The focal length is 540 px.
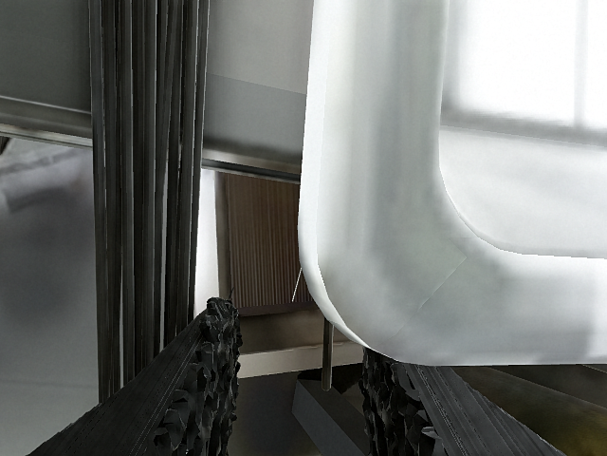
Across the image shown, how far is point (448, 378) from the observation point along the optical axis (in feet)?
0.229

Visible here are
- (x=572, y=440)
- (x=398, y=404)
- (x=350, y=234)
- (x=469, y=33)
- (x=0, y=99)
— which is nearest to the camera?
(x=350, y=234)

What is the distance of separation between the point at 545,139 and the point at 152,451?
104mm

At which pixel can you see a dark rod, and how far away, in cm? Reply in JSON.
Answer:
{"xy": [327, 343], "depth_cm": 11.1}

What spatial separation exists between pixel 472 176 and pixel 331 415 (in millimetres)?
532

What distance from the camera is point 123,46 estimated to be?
0.308ft

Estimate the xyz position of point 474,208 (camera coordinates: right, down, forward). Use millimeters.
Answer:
(20, -2, 64)

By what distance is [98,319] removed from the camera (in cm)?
9.7

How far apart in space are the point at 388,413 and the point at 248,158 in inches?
2.37

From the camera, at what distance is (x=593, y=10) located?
4.90 inches

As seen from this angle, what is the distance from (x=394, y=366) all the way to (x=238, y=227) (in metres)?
0.503

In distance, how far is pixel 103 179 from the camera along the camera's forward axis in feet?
0.315

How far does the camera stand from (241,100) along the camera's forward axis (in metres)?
0.106

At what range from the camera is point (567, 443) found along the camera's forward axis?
0.511 m

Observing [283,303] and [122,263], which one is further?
[283,303]

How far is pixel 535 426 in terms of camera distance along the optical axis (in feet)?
1.826

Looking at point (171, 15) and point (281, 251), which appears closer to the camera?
point (171, 15)

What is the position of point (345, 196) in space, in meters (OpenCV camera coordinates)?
(0.004, -0.003, 0.047)
